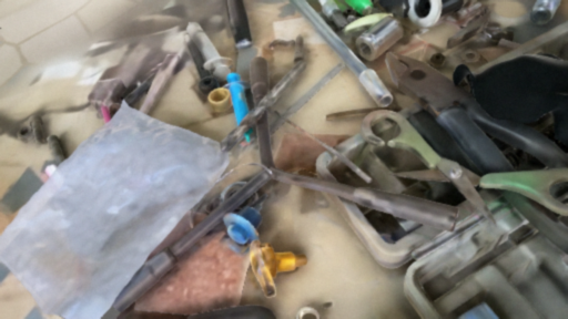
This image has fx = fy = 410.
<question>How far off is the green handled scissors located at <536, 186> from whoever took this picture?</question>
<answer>23.0 centimeters</answer>
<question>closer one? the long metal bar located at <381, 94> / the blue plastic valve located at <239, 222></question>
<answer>the blue plastic valve</answer>
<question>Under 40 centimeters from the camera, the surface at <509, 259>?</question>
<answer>yes</answer>
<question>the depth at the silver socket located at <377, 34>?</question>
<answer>36.6 centimeters</answer>
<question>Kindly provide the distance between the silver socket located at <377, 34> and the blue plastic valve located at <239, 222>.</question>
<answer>21.4 centimeters</answer>
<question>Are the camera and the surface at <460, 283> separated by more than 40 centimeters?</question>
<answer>no</answer>
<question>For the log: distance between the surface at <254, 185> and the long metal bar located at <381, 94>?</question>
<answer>12.9 centimeters</answer>
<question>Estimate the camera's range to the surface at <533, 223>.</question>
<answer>23.9 centimeters</answer>
